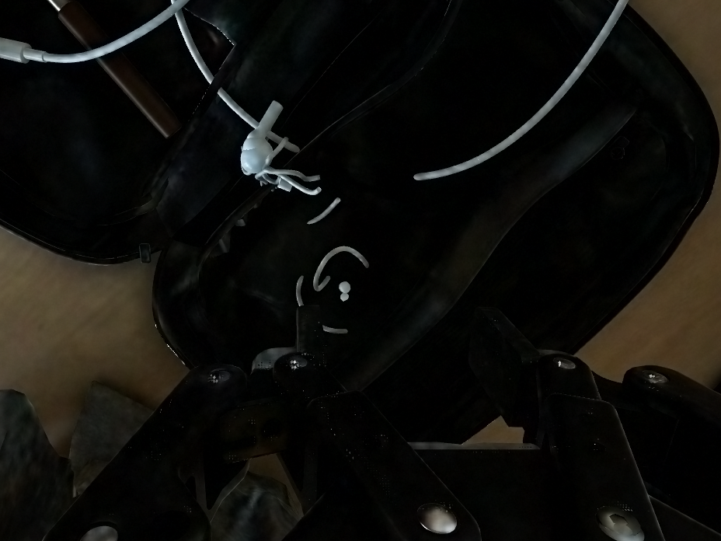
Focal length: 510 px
(1) Should the end effector go left or right so it's aligned with the white charging cable at <8, 50>?
Solution: left
(2) Should the end effector go left or right so it's aligned with the slim brown stick at <131, 76>?
Solution: left
(3) Should the end effector go left or right so it's aligned with the white tangled strands at <255, 150>?
Solution: left
(4) Should the end effector go left or right so it's aligned with the surface at <478, 58>?
Solution: right
(5) Should the end effector go left or right so it's aligned with the surface at <178, 262>?
Solution: left
(6) how far ahead of the gripper tips is the surface at <478, 58> along its axis
A rough figure will do. Don't use digits.
Solution: six centimetres
